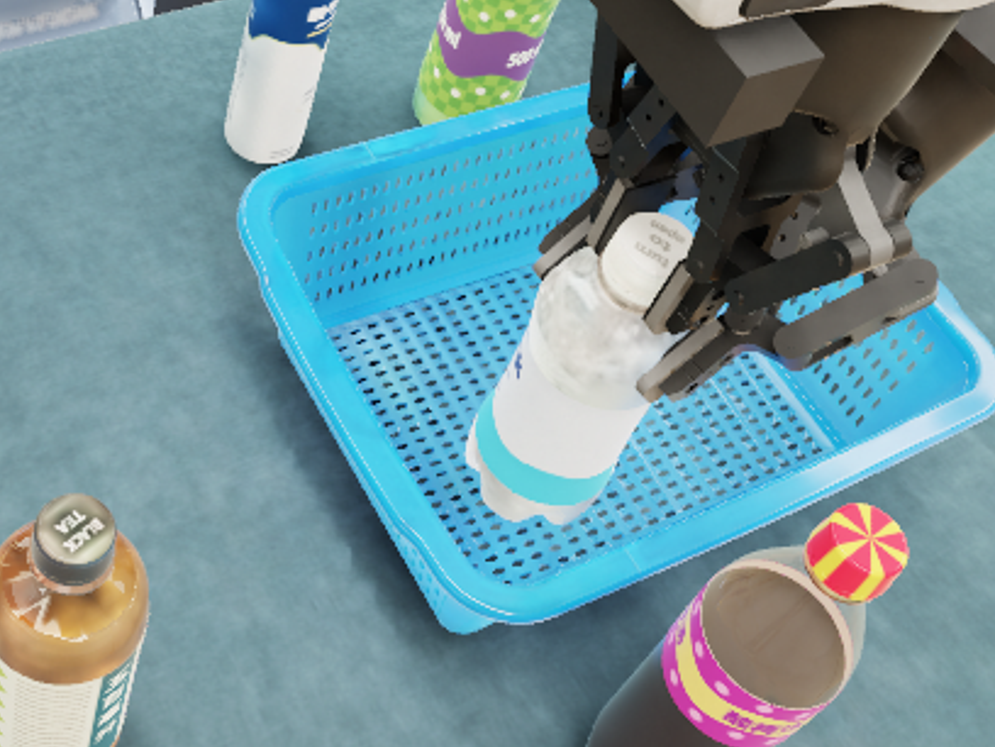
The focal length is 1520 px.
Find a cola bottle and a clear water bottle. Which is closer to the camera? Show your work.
Cola bottle: at (684, 718), depth ≈ 62.5 cm
Clear water bottle: at (601, 338), depth ≈ 53.8 cm
Comparison: 53.8 < 62.5
Closer: clear water bottle
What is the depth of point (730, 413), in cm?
87.4
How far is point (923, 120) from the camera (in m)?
0.513
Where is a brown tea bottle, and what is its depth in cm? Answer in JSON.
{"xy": [28, 657], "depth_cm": 55.9}
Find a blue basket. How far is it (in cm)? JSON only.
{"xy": [962, 379], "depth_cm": 80.0}
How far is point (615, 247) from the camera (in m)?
0.527
